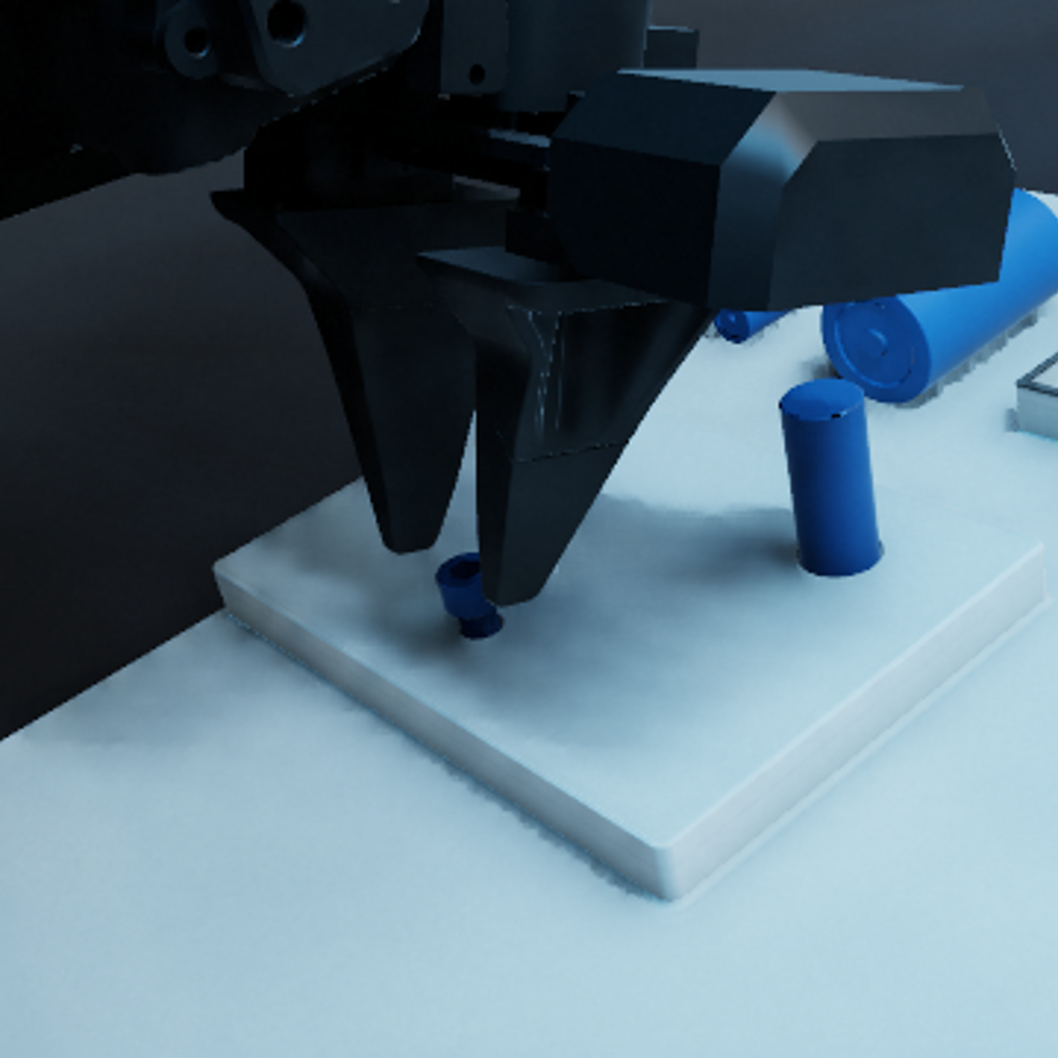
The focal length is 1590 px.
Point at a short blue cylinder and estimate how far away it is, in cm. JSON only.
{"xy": [839, 506], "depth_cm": 30.2}
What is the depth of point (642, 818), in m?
0.266
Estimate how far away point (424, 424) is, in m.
0.319
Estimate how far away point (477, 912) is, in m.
0.275
